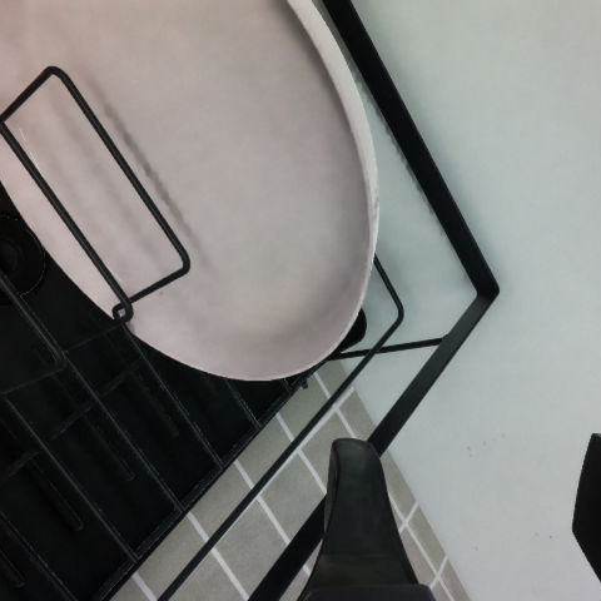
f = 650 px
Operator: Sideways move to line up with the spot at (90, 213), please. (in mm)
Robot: 104 millimeters to the left
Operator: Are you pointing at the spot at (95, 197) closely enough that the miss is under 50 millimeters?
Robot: No
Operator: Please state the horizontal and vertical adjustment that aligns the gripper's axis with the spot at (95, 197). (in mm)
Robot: 99 millimeters to the left; 13 millimeters up
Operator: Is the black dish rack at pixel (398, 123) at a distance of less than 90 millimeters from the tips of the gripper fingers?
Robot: No
